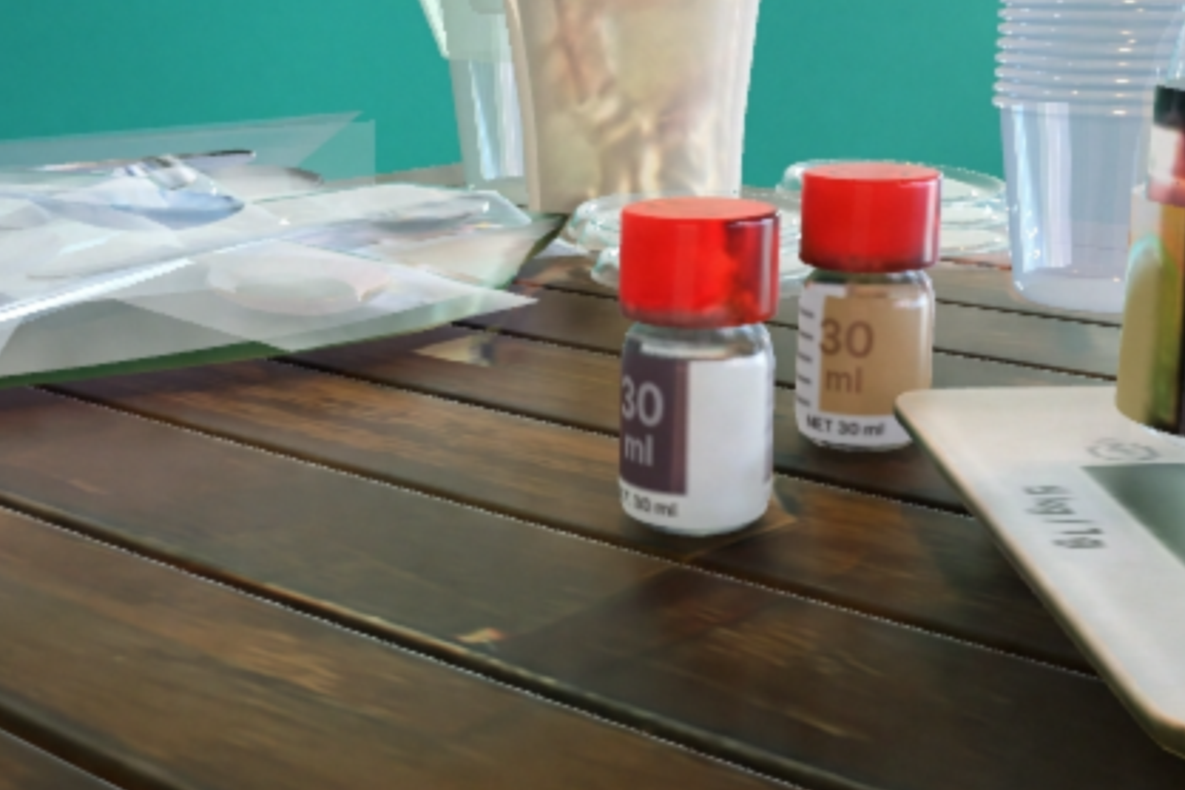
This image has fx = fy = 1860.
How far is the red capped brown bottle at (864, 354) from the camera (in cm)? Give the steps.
True span ~ 3.3 cm
Edges: (862, 451), (867, 273)
Apparent span = sqrt((867 - 862)**2 + (451 - 273)**2) = 178 px
Depth = focal length * true span / apparent span = 1860 * 3.3 / 178 = 34.5 cm
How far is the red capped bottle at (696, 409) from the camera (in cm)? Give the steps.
True span ~ 3.3 cm
Edges: (696, 329), (696, 533)
Apparent span = 533 - 329 = 204 px
Depth = focal length * true span / apparent span = 1860 * 3.3 / 204 = 30.1 cm
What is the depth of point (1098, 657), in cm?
21.0
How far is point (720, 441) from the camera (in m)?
0.30
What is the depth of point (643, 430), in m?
0.30
